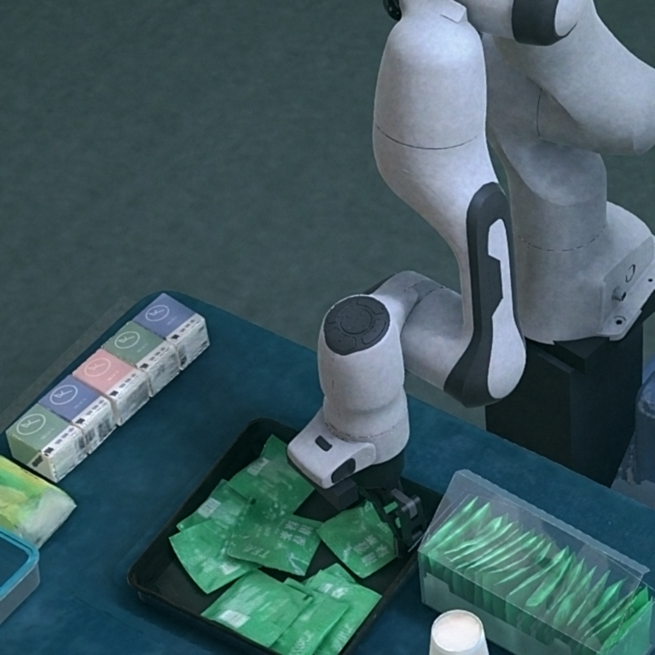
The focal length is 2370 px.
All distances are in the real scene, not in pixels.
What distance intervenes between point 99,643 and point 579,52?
0.820 meters

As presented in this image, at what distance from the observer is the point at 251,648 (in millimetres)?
2536

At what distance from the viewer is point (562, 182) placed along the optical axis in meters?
2.651

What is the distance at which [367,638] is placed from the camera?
100.52 inches

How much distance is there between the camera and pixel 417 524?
100.33 inches

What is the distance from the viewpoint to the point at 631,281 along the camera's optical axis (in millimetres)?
2832

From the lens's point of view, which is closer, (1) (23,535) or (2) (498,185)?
(2) (498,185)

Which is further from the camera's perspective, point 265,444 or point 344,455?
point 265,444

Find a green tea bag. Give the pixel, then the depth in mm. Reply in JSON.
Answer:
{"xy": [257, 614], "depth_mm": 2561}

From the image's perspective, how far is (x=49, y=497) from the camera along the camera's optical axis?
2.684 metres

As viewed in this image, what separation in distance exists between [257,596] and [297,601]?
4.7 cm

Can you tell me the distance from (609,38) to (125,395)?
0.709 m

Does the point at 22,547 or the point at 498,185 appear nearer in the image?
the point at 498,185

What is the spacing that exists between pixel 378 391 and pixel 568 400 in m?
0.479

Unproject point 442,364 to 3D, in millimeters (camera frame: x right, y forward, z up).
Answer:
(117, 2425, -38)

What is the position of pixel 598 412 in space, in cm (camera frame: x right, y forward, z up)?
(33.2, 290.2, -10.4)

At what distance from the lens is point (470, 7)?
2.270 meters

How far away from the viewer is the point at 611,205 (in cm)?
284.7
